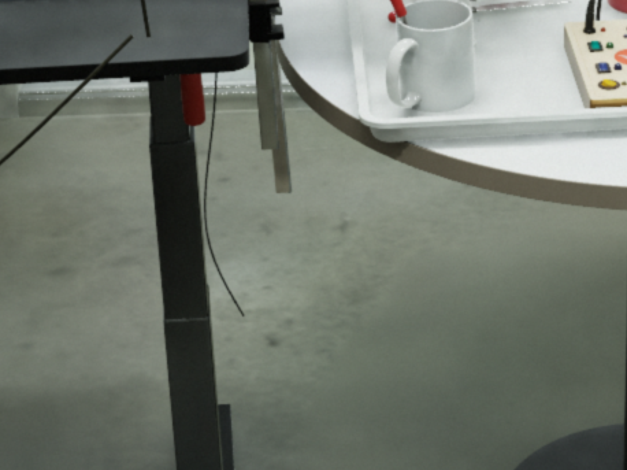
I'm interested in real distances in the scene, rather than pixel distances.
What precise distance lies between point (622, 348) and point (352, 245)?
20.12 inches

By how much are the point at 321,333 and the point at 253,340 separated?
100mm

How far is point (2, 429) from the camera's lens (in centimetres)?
327.7

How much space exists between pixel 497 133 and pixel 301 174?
1526 mm

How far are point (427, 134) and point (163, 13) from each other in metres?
0.297

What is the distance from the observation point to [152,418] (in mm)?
3283

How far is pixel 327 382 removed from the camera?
3340mm

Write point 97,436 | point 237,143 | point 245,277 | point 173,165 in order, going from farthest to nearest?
1. point 237,143
2. point 245,277
3. point 97,436
4. point 173,165

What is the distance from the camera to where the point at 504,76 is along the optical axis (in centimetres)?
249.9

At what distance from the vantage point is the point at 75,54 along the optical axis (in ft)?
7.419

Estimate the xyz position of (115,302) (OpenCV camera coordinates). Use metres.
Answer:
(-0.302, 0.102, 3.563)

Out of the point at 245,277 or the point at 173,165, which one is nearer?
the point at 173,165

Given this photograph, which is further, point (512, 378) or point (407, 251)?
point (407, 251)

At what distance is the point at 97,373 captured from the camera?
11.125 feet

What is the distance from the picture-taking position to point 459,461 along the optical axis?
3.158m

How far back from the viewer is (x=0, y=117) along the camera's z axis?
4125 millimetres

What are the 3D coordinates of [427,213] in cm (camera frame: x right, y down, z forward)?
(18.5, -3.5, 376.0)
